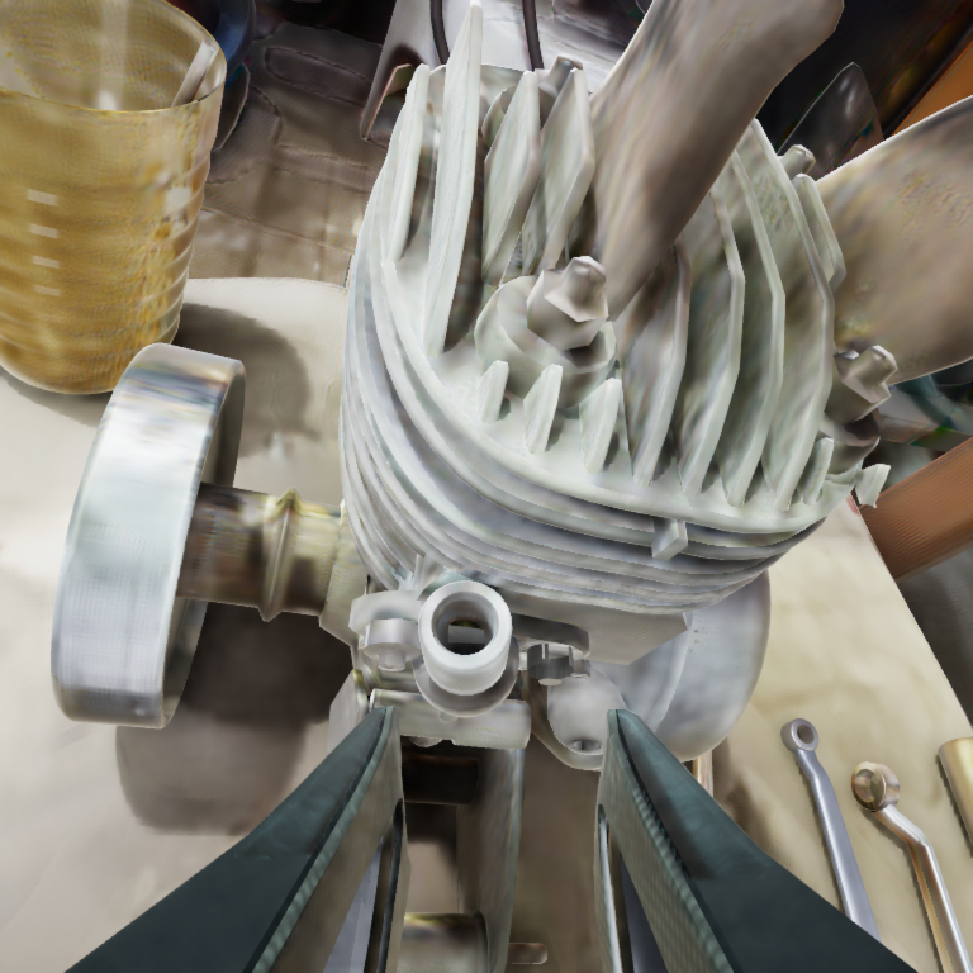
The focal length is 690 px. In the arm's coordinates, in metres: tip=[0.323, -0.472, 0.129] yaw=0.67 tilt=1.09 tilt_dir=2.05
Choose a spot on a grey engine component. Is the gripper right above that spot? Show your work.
Grey engine component: pixel (474, 620)
Going straight down, the gripper lands at: (303, 905)
Gap right in the image ~ 0.005 m
Gap up in the image ~ 0.033 m
Image right, in the arm's axes = (cos(yaw), sin(yaw)) = (cos(0.67), sin(0.67)) = (0.784, 0.621)
Image up, in the arm's axes = (-sin(yaw), cos(yaw)) = (-0.621, 0.784)
Move = gap right * image right + gap up * image up = 0.005 * (0.784, 0.621) + 0.033 * (-0.621, 0.784) = (-0.017, 0.029) m
New position = tip + move = (0.323, -0.472) + (-0.017, 0.029) = (0.306, -0.443) m
Length of the move = sqrt((-0.017)**2 + 0.029**2) = 0.034 m
Lined up (within 0.02 m)? 0.034 >= 0.02, so no
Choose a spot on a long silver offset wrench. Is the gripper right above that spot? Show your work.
Long silver offset wrench: pixel (921, 862)
Going straight down, the gripper lands at: (303, 905)
Gap right in the image ~ 0.291 m
Gap up in the image ~ 0.031 m
Image right, in the arm's axes = (cos(yaw), sin(yaw)) = (cos(0.67), sin(0.67)) = (0.784, 0.621)
Image up, in the arm's axes = (-sin(yaw), cos(yaw)) = (-0.621, 0.784)
Move = gap right * image right + gap up * image up = 0.291 * (0.784, 0.621) + 0.031 * (-0.621, 0.784) = (0.209, 0.205) m
New position = tip + move = (0.323, -0.472) + (0.209, 0.205) = (0.532, -0.267) m
Length of the move = sqrt(0.209**2 + 0.205**2) = 0.293 m
Lined up (within 0.02 m)? 0.293 >= 0.02, so no
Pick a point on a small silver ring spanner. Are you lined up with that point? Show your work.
Small silver ring spanner: pixel (843, 855)
Going straight down, the gripper lands at: (303, 905)
Gap right in the image ~ 0.245 m
Gap up in the image ~ 0.031 m
Image right, in the arm's axes = (cos(yaw), sin(yaw)) = (cos(0.67), sin(0.67)) = (0.784, 0.621)
Image up, in the arm's axes = (-sin(yaw), cos(yaw)) = (-0.621, 0.784)
Move = gap right * image right + gap up * image up = 0.245 * (0.784, 0.621) + 0.031 * (-0.621, 0.784) = (0.173, 0.176) m
New position = tip + move = (0.323, -0.472) + (0.173, 0.176) = (0.496, -0.296) m
Length of the move = sqrt(0.173**2 + 0.176**2) = 0.247 m
Lined up (within 0.02 m)? 0.247 >= 0.02, so no
